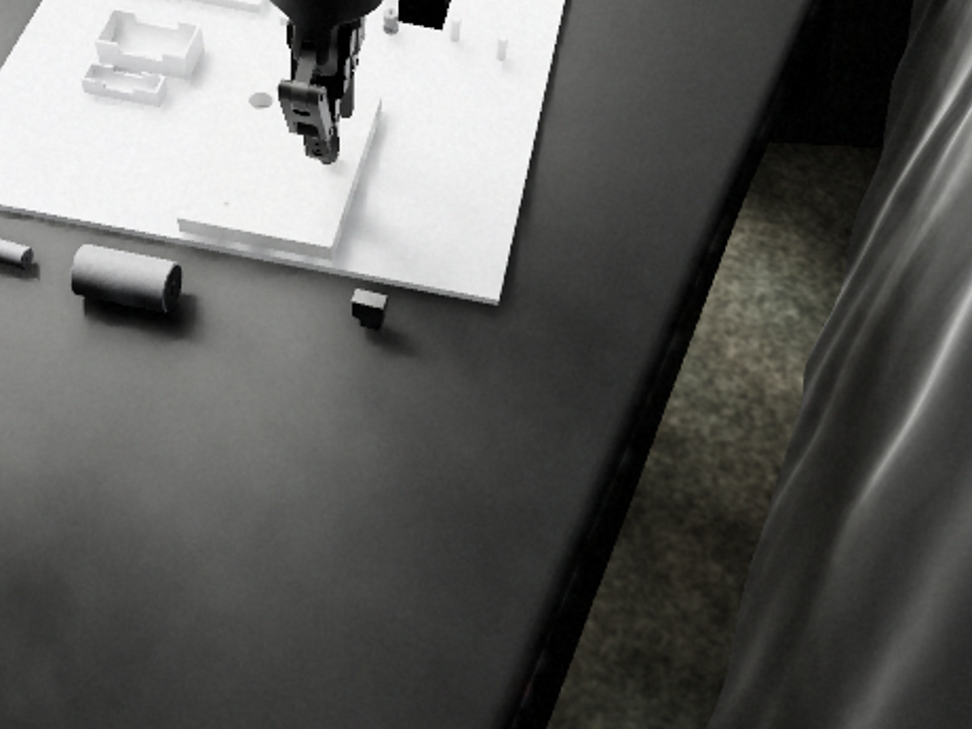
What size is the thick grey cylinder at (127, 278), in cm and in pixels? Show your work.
True size ≈ 6.6 cm
Opposite edges: (72, 267), (181, 289)
Apparent size = √((181 − 72)² + (289 − 267)²) = 111 px
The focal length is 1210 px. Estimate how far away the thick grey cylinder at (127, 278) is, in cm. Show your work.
Depth = focal length × true size ÷ apparent size = 1210 × 6.6 ÷ 111 = 71.9 cm
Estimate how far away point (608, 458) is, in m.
0.748
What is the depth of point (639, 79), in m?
0.944
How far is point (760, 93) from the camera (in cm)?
94.9
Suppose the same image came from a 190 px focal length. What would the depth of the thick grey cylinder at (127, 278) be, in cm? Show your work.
Depth = focal length × true size ÷ apparent size = 190 × 6.6 ÷ 111 = 11.3 cm
